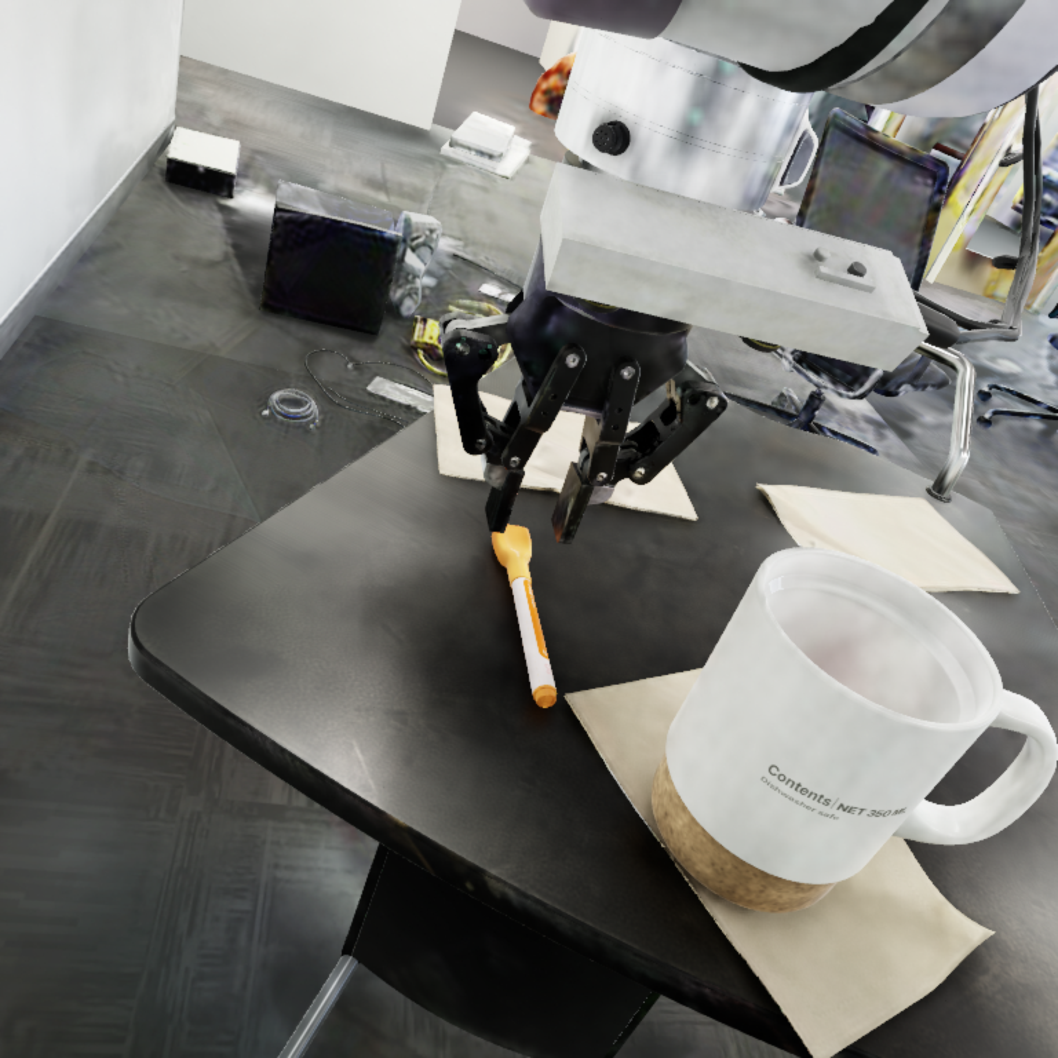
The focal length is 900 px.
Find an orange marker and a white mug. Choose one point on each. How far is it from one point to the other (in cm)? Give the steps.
Orange marker: at (521, 586), depth ~ 44.0 cm
White mug: at (832, 642), depth ~ 35.5 cm
Offset in the image plane ~ 12.5 cm
Depth offset = 44.0 - 35.5 = 8.5 cm
Distance = sqrt(offset in the image plane**2 + depth offset**2) = sqrt(12.5**2 + 8.5**2) = 15.1 cm
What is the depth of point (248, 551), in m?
0.416
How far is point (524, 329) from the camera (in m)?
0.381
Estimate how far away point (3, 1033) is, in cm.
108.1
